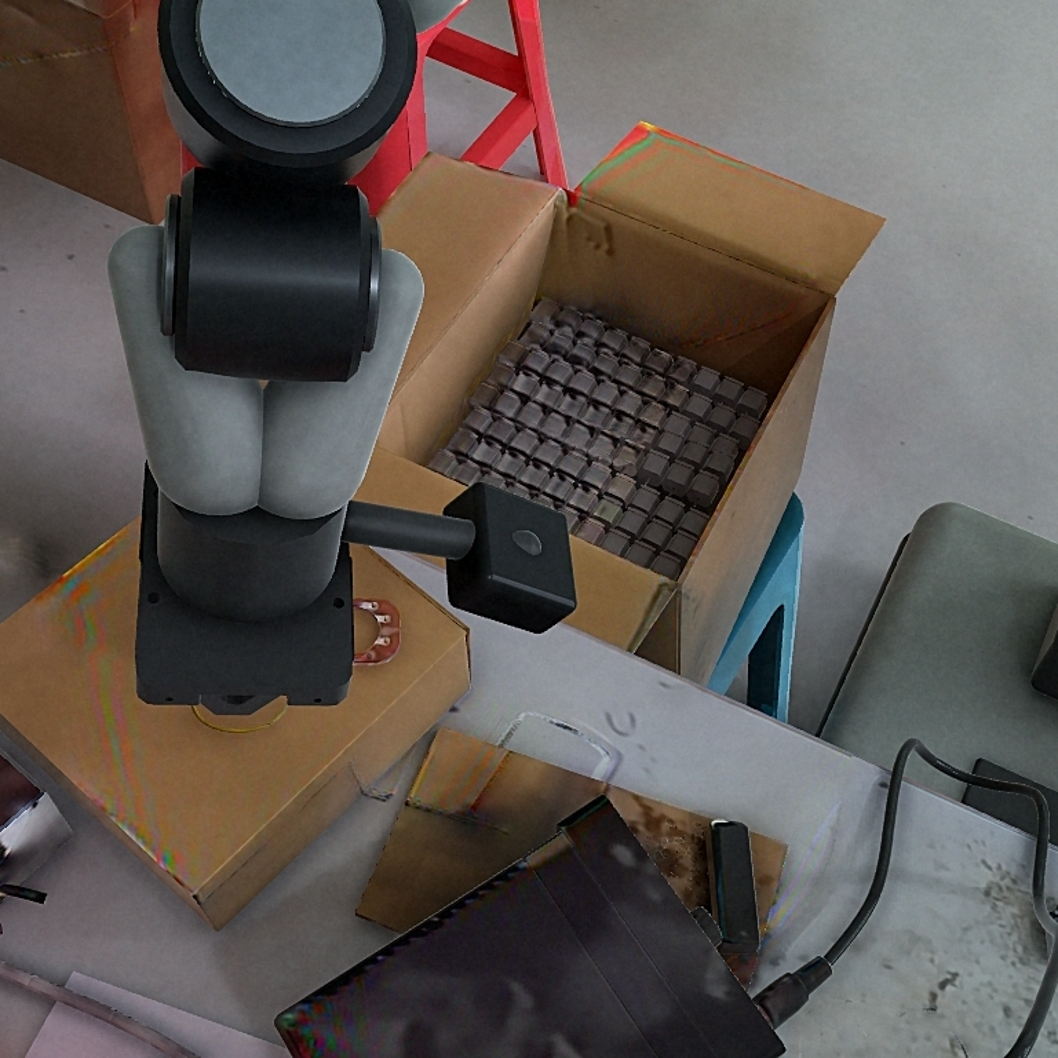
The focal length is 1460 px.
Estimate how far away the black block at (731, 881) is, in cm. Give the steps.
Real span ≈ 5.6 cm
Endpoints: (725, 819), (739, 954)
Span in pixels = √((739 − 725)² + (954 − 819)²) = 136 px
Distance from the camera = focal length × real span ÷ span in pixels = 1460 × 5.6 ÷ 136 = 60.1 cm
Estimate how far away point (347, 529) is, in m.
0.468
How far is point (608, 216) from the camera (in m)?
1.068
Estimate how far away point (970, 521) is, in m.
1.485
